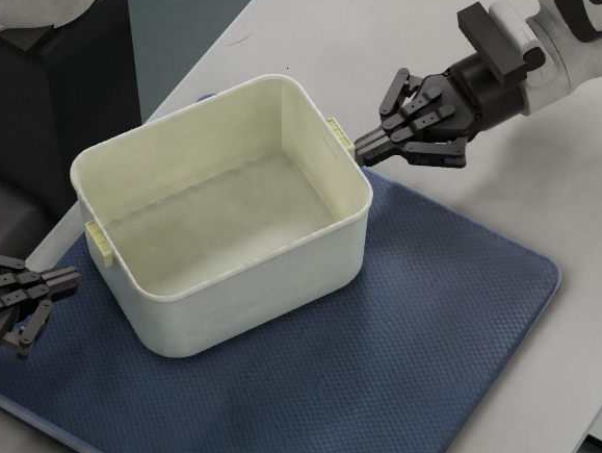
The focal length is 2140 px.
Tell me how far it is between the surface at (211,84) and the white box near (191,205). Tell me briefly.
Straight line: 0.18 m.

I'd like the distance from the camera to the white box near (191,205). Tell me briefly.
Somewhere near 2.15 m.

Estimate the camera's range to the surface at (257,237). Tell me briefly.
It's 2.13 m away.

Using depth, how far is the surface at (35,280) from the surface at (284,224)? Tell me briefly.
Close to 0.27 m.

